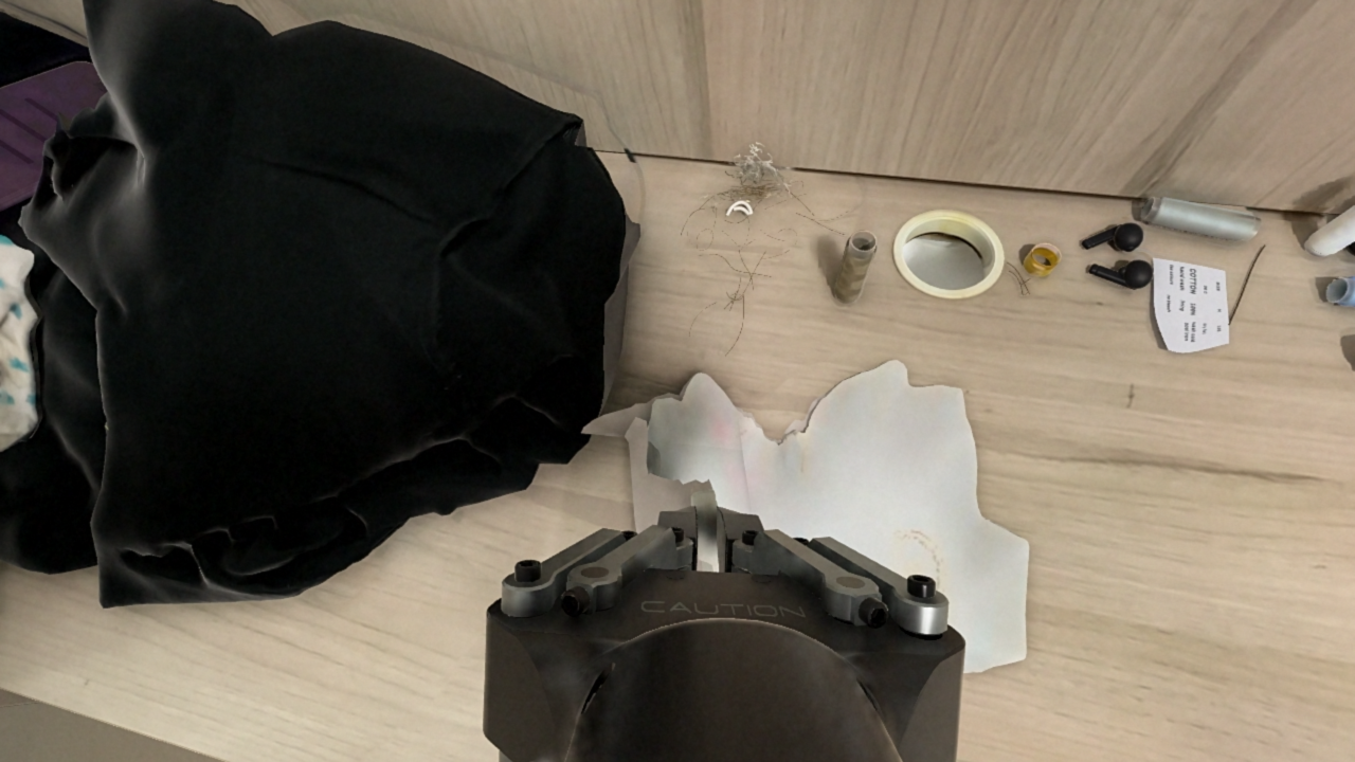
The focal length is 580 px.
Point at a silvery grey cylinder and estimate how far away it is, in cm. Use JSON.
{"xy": [1200, 220], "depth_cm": 37.7}
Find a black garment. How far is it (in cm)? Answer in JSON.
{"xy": [303, 183], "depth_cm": 30.8}
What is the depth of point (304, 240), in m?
0.306
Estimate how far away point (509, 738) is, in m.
0.106
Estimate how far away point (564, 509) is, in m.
0.366
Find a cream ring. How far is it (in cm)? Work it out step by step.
Position in the image: (927, 220)
Edge pixels: (892, 254), (1003, 254)
Span in pixels = 1003 - 892 = 111 px
Actual span ≈ 7.3 cm
Distance = focal length × actual span / span in pixels = 580 × 7.3 / 111 = 38.1 cm
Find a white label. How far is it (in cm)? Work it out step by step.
Position in the image: (1190, 301)
Edge pixels: (1153, 305), (1226, 304)
Span in pixels = √((1226 - 1153)² + (305 - 304)²) = 73 px
Actual span ≈ 4.5 cm
Distance = focal length × actual span / span in pixels = 580 × 4.5 / 73 = 35.8 cm
